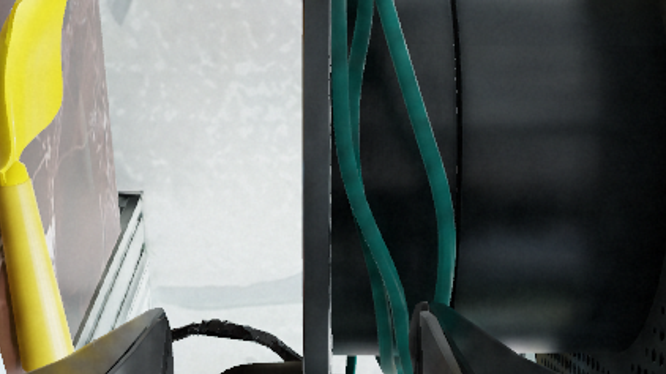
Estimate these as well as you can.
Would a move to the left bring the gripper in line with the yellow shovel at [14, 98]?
yes

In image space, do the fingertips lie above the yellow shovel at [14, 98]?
no

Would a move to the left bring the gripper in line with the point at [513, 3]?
no

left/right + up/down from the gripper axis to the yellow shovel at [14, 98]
0.142 m to the left; 0.091 m down

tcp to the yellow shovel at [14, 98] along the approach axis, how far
0.343 m

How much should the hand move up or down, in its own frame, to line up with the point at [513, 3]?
0.032 m up

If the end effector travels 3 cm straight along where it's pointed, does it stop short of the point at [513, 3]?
yes

